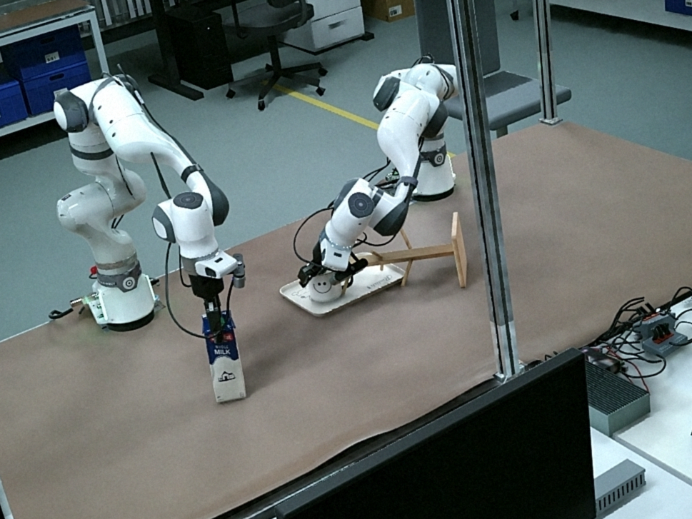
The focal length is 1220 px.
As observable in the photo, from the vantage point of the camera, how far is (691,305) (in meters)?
3.034

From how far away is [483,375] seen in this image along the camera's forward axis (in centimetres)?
284.2

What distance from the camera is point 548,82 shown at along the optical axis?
13.702 ft

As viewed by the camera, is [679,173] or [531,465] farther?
[679,173]

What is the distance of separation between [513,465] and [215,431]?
100.5 centimetres

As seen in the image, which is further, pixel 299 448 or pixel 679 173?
pixel 679 173

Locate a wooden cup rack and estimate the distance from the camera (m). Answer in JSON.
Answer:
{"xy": [457, 248], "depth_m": 3.200}

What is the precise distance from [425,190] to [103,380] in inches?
47.68

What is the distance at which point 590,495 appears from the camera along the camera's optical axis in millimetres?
2146

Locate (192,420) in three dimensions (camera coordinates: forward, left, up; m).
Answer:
(2.880, 0.364, -0.382)

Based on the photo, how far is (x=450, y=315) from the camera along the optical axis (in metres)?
3.144

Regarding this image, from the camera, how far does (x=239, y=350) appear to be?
3.145 meters

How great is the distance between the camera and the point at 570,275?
10.614ft

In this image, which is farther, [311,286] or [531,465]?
[311,286]

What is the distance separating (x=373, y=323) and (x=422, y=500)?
1.275 metres

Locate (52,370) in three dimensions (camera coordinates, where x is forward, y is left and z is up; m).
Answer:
(3.194, 0.771, -0.293)

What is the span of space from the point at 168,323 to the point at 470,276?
2.749ft

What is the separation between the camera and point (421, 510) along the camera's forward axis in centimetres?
191.3
